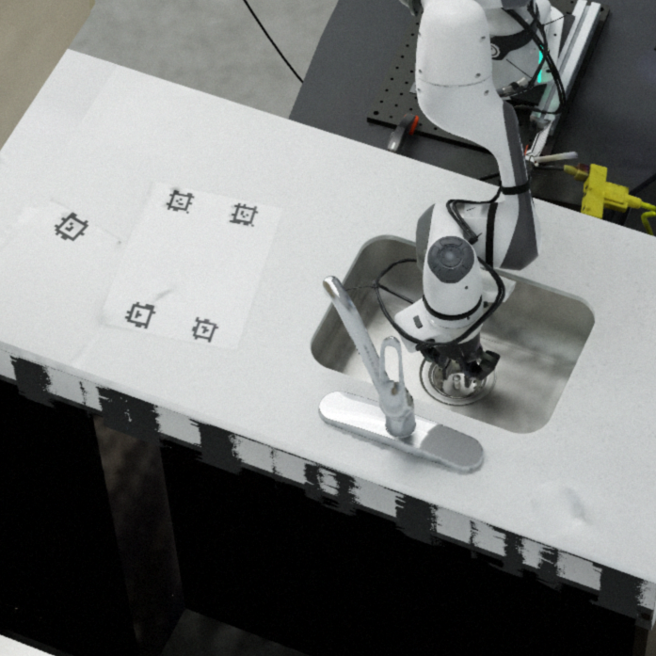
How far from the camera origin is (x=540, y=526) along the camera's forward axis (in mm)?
3639

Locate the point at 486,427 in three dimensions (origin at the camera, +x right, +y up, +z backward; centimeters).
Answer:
(23.0, -14.5, -373.9)

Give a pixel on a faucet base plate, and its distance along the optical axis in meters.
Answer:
[461, 444], 3.709 meters

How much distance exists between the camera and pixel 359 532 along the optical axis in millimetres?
4079

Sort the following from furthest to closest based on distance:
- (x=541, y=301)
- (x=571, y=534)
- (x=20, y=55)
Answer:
(x=541, y=301)
(x=571, y=534)
(x=20, y=55)

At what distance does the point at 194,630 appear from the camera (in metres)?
4.543

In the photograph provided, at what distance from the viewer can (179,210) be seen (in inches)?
157.10

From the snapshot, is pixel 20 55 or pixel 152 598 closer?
pixel 20 55

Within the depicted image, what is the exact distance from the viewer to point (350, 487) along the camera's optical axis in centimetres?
360.8

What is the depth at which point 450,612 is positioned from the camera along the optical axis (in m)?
4.160

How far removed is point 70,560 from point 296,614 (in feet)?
1.394

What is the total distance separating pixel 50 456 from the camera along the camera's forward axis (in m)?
3.956

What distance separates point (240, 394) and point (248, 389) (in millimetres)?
16

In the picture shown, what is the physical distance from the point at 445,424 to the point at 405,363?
10.49 inches

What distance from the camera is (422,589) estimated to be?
414.0 centimetres

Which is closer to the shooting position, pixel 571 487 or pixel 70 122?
pixel 571 487

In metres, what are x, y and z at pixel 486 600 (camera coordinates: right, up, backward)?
(0.251, -0.432, -4.077)

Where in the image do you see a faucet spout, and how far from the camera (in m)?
[352, 318], 3.704 m

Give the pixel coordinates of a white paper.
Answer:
(220,248)

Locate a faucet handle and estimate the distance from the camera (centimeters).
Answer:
(390,404), 365.0 centimeters

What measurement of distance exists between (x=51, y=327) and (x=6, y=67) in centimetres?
61.0
